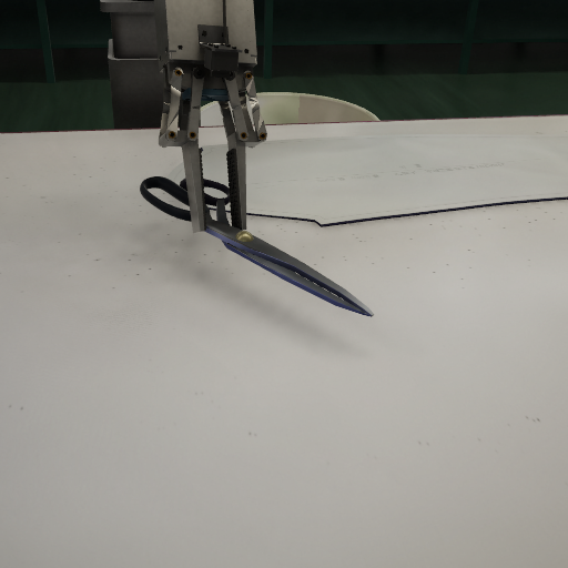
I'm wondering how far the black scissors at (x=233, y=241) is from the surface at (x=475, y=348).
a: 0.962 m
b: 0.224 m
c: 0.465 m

b

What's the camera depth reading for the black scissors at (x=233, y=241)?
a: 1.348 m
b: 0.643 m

b

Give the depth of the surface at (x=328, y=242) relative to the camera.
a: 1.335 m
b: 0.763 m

b

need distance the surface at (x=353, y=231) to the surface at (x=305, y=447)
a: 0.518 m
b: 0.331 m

b

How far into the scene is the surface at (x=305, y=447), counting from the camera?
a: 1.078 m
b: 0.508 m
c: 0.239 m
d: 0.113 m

b

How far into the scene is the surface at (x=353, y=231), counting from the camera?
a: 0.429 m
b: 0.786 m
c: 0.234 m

b

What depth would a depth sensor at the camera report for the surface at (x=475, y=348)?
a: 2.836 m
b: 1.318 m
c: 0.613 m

c

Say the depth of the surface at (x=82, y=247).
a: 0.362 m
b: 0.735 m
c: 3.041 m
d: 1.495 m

b

